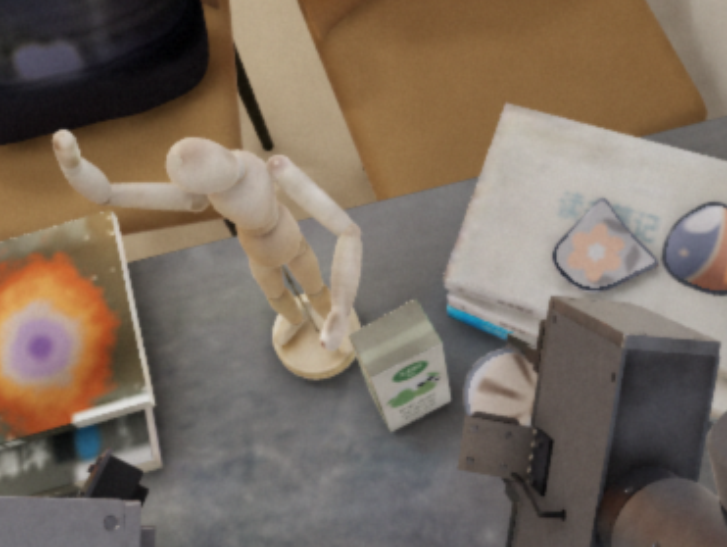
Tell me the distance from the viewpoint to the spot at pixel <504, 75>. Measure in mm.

1219

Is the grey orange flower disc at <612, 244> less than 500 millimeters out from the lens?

No.

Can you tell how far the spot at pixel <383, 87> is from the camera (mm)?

1233

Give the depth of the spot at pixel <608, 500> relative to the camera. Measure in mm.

414

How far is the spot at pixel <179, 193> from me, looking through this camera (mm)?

585

